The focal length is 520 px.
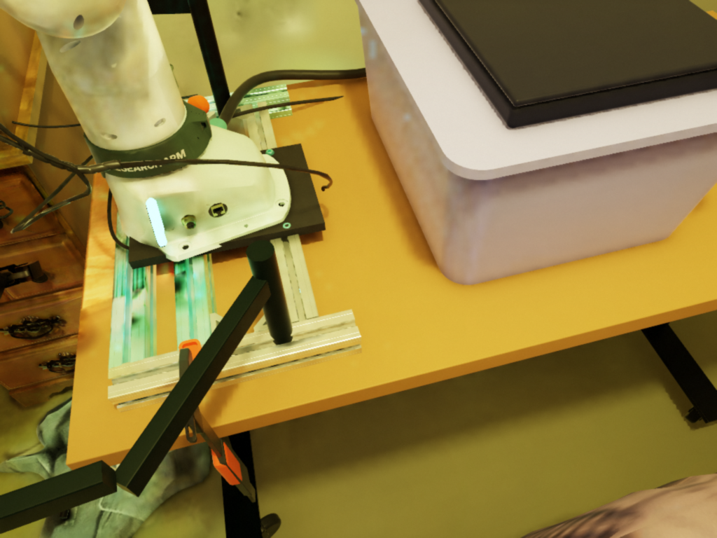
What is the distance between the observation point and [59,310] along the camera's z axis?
112.0cm

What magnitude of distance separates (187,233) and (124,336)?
0.143m

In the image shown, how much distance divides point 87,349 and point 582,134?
0.588m

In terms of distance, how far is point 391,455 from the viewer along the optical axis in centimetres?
127.7

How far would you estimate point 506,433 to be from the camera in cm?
130.4

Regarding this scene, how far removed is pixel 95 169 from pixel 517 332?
18.76 inches

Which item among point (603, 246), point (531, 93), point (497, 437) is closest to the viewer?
point (531, 93)

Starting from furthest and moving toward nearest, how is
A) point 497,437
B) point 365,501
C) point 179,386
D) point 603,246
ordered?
1. point 497,437
2. point 365,501
3. point 603,246
4. point 179,386

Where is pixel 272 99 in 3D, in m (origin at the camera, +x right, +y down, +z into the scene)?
(-0.143, -0.280, 0.854)

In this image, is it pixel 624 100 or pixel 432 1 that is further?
pixel 432 1

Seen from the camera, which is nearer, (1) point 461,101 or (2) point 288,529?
(1) point 461,101

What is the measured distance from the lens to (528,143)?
0.482 meters

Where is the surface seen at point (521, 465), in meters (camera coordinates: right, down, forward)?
(0.395, 0.476, 1.256)

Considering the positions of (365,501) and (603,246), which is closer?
(603,246)

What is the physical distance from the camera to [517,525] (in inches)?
46.29

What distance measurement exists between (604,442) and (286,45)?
133.7cm

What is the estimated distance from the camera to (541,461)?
1.260m

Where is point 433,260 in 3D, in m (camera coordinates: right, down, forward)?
(0.098, -0.011, 0.678)

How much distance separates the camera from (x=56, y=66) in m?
0.496

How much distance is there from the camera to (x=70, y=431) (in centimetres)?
55.3

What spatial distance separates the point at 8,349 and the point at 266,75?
34.96 inches

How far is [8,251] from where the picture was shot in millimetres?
967

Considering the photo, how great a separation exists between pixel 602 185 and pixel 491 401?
927 millimetres
